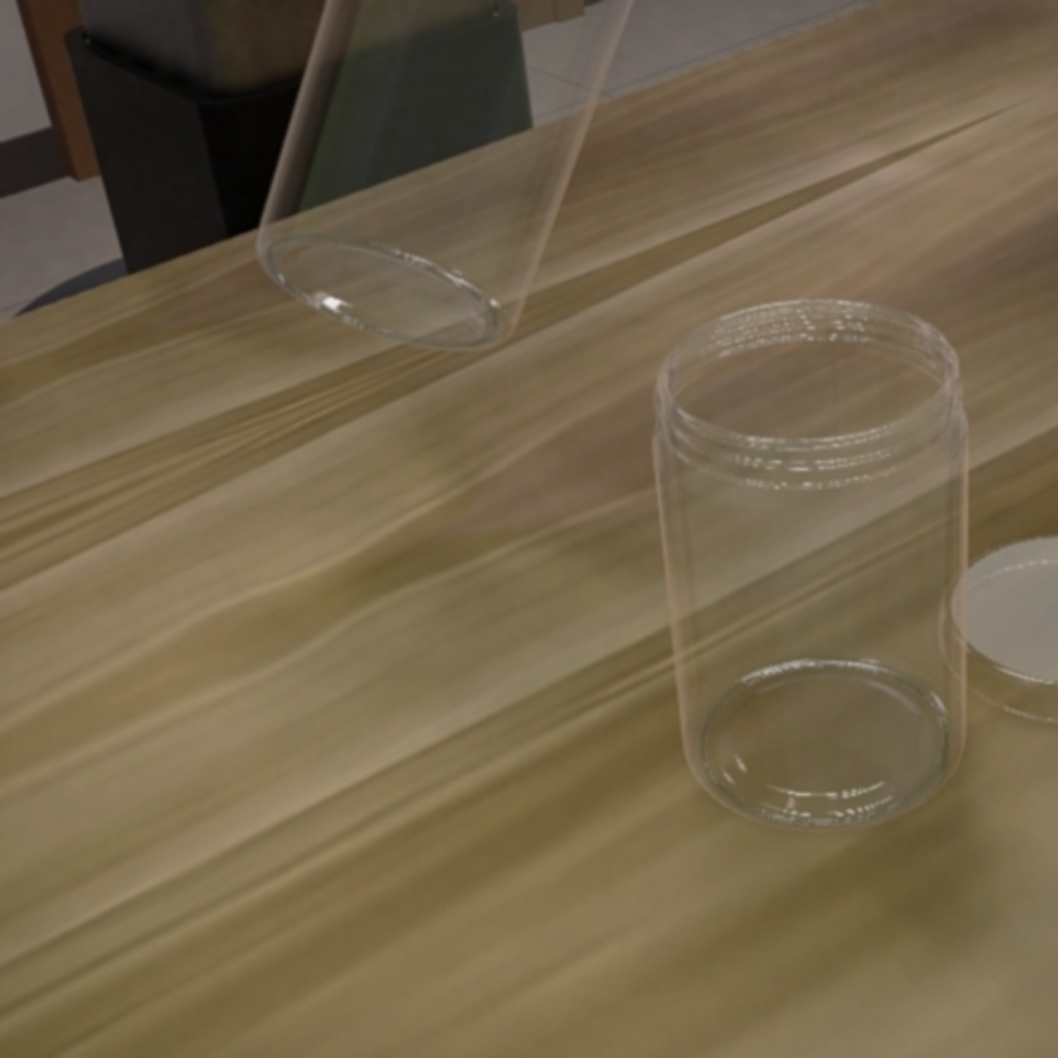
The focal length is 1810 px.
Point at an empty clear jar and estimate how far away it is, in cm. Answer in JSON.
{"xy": [799, 537], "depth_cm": 37.1}
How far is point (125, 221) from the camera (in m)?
0.89
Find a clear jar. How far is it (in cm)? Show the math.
Pixel: (393, 89)
Edges: (294, 106), (567, 186)
Size in the image = sqrt((567 - 294)^2 + (186 - 106)^2) = 284 px
Actual size: about 7.1 cm
Depth = focal length * actual size / size in the image = 1810 * 7.1 / 284 = 45.2 cm
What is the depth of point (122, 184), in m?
0.87
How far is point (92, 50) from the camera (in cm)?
83.6
